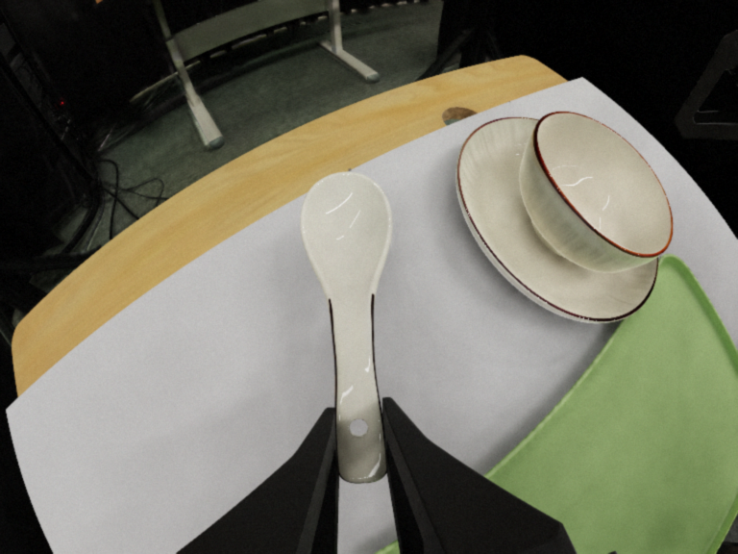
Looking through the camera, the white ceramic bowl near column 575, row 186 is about 21.4 centimeters away.
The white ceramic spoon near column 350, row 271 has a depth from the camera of 14.3 centimeters.
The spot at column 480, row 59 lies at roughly 114.8 centimeters from the camera.
